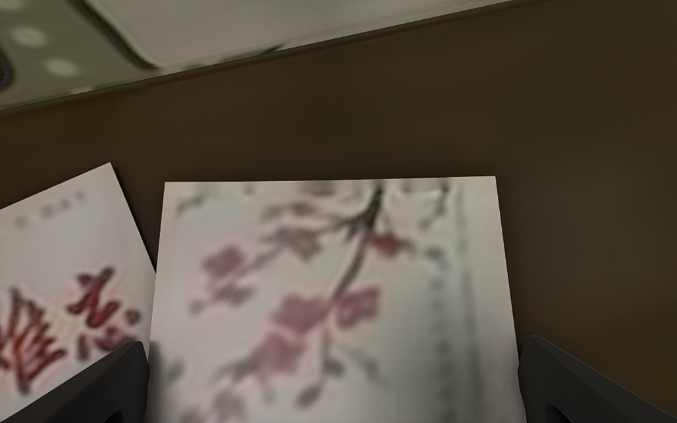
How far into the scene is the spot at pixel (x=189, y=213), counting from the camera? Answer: 12.0 cm
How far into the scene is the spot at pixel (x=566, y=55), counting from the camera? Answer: 16.5 cm
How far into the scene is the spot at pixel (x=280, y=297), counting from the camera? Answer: 11.4 cm
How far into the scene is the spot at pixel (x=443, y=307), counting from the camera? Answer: 11.4 cm
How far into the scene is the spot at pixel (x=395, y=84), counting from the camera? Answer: 16.0 cm
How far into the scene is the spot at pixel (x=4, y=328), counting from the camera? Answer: 13.2 cm
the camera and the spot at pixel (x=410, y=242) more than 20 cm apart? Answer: No
